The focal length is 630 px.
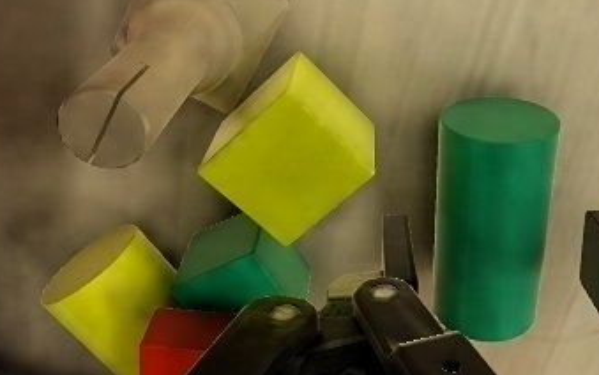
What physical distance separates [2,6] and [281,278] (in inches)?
3.80

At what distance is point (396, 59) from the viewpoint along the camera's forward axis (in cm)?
16.1

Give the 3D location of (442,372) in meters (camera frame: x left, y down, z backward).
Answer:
(-0.021, 0.026, -0.090)

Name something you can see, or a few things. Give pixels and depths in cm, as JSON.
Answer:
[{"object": "green cylinder block", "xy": [495, 204], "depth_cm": 14.5}, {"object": "yellow cube", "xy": [262, 165], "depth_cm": 14.7}]

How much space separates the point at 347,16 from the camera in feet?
0.516

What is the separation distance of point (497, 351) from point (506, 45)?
0.346ft

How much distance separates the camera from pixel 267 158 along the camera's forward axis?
0.146m

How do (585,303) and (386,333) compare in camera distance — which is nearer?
(386,333)

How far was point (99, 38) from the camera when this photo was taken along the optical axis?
6.57 inches

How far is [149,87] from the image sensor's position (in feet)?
0.348

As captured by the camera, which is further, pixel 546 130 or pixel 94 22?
pixel 94 22

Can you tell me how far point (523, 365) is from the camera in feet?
0.686

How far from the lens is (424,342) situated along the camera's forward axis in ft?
0.319

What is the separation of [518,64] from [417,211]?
5.2 cm

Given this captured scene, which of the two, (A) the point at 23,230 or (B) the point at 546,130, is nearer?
(B) the point at 546,130

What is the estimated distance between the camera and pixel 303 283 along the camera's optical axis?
0.183 m

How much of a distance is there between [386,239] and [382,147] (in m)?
0.037

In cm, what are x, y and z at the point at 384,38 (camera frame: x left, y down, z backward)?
(-2.2, -3.8, -15.9)
